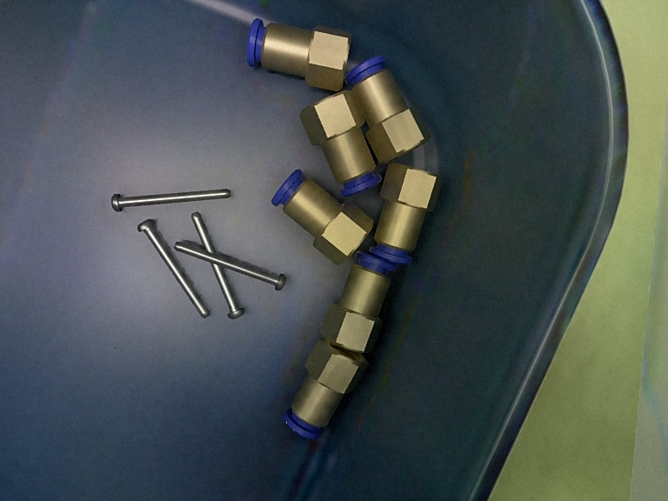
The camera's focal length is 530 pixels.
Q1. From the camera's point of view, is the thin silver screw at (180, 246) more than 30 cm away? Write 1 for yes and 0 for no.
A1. 0

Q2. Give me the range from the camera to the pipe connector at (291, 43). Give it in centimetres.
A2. 14.0

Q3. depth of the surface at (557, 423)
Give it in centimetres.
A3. 17.4

